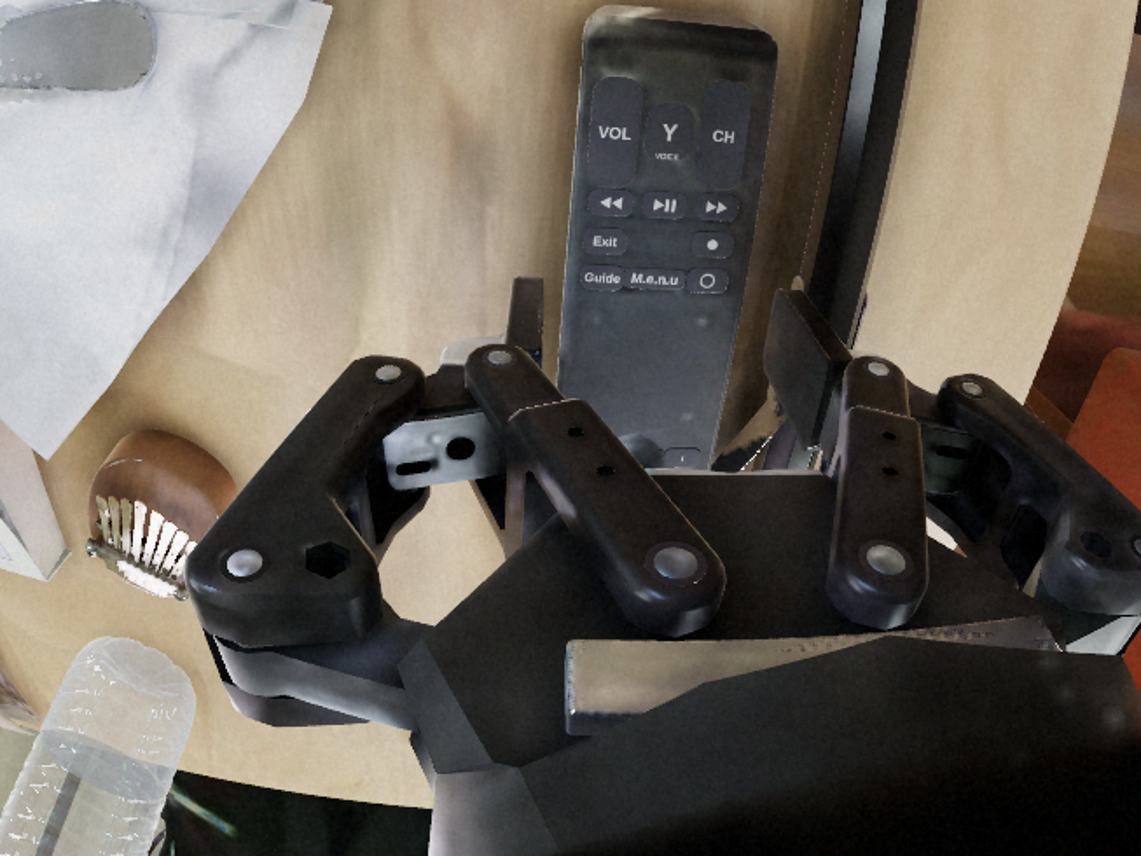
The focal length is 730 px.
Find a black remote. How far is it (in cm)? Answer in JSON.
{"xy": [652, 138], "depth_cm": 15.7}
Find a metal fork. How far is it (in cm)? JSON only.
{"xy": [65, 48], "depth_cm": 15.6}
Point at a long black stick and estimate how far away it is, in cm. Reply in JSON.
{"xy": [886, 69], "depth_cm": 14.0}
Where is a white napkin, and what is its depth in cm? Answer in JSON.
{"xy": [39, 308], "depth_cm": 18.1}
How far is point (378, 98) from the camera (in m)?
0.17
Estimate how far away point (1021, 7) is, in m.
0.15
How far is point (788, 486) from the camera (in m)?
0.10
